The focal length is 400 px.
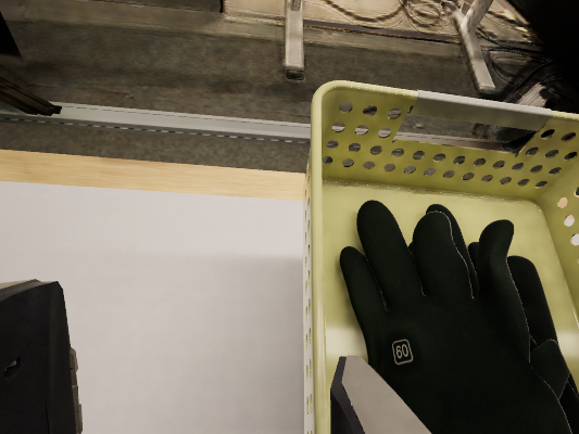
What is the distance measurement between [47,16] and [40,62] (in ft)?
0.768

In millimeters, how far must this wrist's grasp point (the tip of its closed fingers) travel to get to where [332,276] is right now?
161

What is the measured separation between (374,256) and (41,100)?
1210 millimetres

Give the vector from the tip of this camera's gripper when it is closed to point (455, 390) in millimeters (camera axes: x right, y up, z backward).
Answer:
(93, -47, -95)

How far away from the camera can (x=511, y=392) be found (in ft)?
0.602

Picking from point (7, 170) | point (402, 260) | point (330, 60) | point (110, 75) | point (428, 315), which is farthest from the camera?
point (330, 60)

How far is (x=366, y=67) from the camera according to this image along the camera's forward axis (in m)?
1.496

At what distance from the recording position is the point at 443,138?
1.311 m

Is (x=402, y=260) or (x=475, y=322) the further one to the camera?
(x=402, y=260)

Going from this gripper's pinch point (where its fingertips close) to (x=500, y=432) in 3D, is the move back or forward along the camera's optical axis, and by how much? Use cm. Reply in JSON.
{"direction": "forward", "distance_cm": 8.6}

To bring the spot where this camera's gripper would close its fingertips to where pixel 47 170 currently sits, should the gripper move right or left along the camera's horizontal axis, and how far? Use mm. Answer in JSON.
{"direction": "left", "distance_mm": 223}

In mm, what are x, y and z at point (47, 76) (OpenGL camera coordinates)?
(-744, 433, -1261)

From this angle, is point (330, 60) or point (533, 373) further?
point (330, 60)

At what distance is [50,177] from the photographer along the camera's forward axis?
40.0cm

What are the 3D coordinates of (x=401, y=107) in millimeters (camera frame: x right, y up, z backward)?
(64, 63, -227)

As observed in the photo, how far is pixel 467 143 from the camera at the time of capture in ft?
4.316

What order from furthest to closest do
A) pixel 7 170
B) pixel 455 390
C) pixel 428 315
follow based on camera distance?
pixel 7 170 > pixel 428 315 > pixel 455 390

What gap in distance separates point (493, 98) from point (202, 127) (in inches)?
43.62

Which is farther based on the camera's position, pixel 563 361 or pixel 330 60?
pixel 330 60

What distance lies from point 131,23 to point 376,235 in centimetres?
151.9

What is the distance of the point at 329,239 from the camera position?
0.257 metres

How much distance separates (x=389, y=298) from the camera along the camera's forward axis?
22.3cm

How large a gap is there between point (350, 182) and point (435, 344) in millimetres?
125

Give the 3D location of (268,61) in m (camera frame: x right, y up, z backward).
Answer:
(-0.072, 0.559, -1.438)

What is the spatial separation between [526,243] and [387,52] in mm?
1466

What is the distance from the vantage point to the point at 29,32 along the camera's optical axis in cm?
134.7

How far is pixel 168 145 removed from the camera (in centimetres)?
119.1
